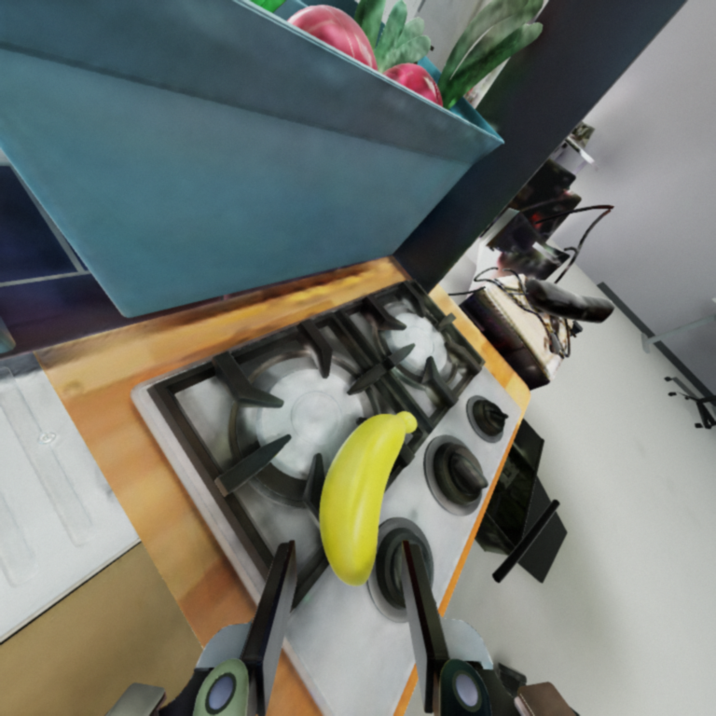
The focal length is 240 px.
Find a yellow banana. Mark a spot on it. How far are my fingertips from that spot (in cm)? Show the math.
Where the fingertips would meet: at (349, 556), depth: about 10.9 cm
Yellow banana: at (353, 484), depth: about 11.2 cm
Forward = object depth - fingertip depth = 11.2 - 10.9 = 0.3 cm
Right of the fingertips: about 0.2 cm
Down from the fingertips: about -3.2 cm
Total distance = sqrt(forward^2 + right^2 + down^2) = sqrt(0.3^2 + 0.2^2 + (-3.2)^2) = 3.2 cm
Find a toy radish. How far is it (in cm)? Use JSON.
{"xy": [443, 93], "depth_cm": 15.8}
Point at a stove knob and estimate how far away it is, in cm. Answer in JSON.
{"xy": [464, 470], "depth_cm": 18.3}
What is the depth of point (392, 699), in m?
0.119
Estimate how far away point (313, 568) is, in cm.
12.3
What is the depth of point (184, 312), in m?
0.177
